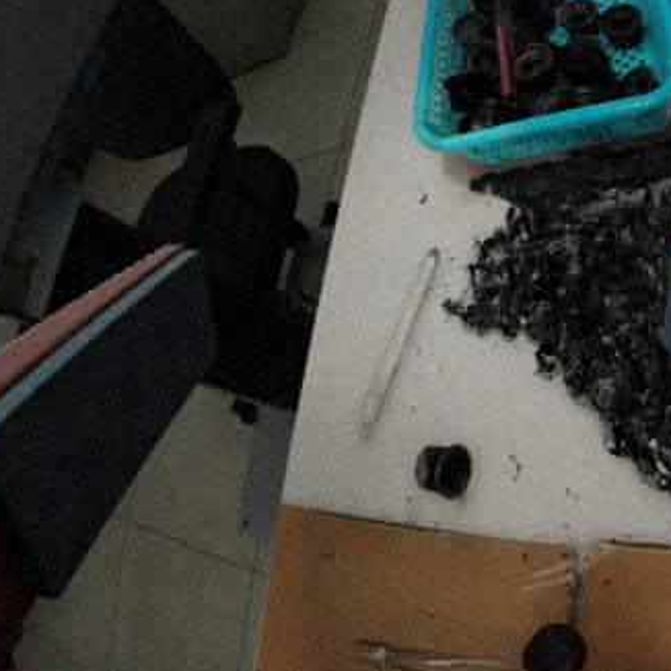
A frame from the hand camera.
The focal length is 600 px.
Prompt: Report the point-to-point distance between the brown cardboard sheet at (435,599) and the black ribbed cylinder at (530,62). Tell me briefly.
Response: I get 16.1 in.

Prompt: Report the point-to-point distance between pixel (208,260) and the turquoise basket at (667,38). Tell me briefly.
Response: I get 35.9 in.

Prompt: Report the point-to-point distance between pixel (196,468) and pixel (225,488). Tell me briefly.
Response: I get 5.6 in.

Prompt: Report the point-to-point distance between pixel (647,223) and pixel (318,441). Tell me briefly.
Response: I get 12.0 in.

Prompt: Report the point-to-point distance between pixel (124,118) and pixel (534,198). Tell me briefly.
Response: I get 38.2 in.

